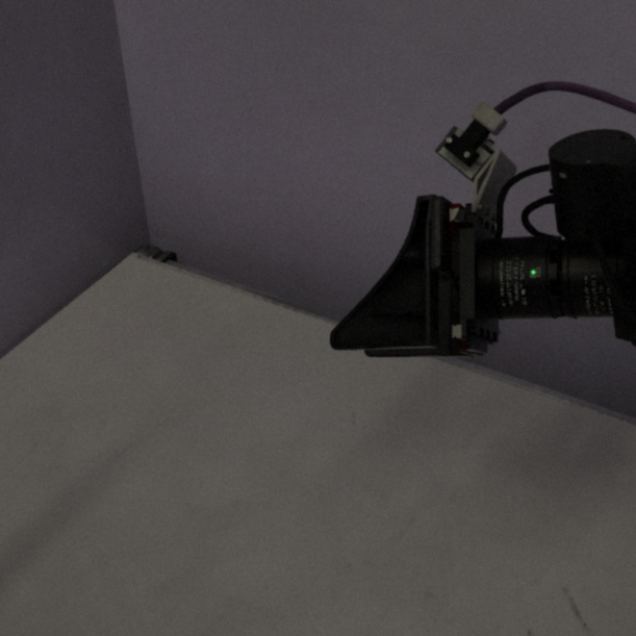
Question: depth of pixel [350, 435]
(in inches) A rough figure will do.
Answer: 47 inches.

Question: Is pixel [553, 285] in excess of 20 inches from the lens? Write 1 for yes and 0 for no.
Answer: 1

Question: What is the distance between the camera and pixel [41, 607], in inches? A rough figure will do.
Answer: 41 inches.

Question: Could you estimate how far pixel [432, 303] is from the camera, in inches? A rough figure will do.
Answer: 33 inches.

